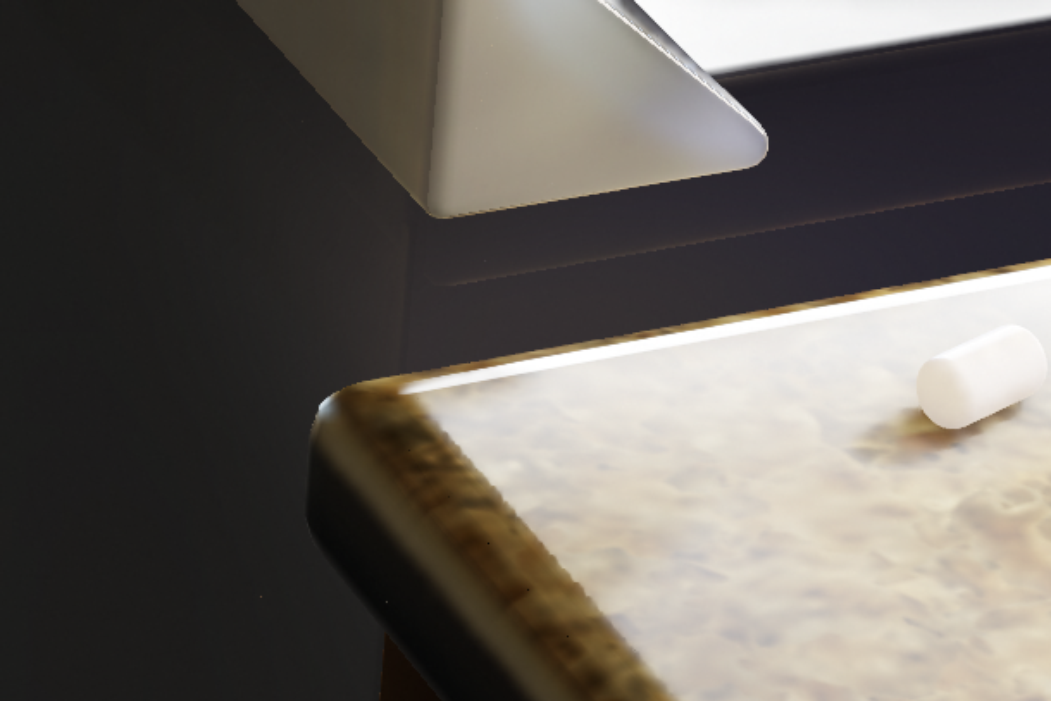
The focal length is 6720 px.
Depth reading at the white cylinder near (991, 369) (centimeters)? Leave out the unit. -> 137
Along whichever side is longest, how long is the white cylinder near (991, 369) (centimeters)? Leave out the unit. -> 3
Across, is the white cylinder near (991, 369) bigger than 4 cm? True or false? -> False.
